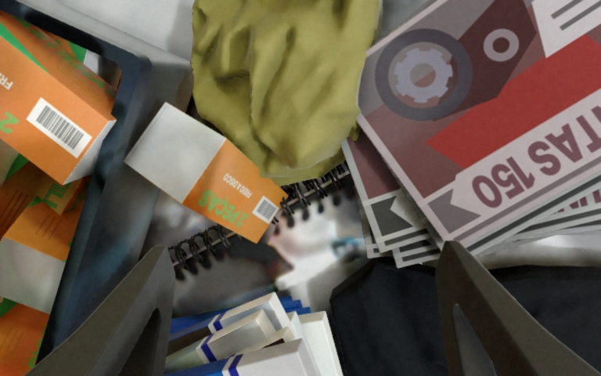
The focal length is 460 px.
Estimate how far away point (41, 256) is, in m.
0.285
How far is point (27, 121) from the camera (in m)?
0.235
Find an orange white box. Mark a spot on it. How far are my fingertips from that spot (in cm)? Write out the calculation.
Where the fingertips would meet: at (304, 258), depth ≈ 12.0 cm
Orange white box: at (193, 175), depth ≈ 24.8 cm
Ahead = object depth − fingertip depth = 24.8 − 12.0 = 12.8 cm
Right of the fingertips ≈ -5.8 cm
Down from the fingertips ≈ -2.5 cm
Straight-line distance = √(ahead² + right² + down²) = √(12.8² + (-5.8)² + (-2.5)²) = 14.3 cm
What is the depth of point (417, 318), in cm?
30.8
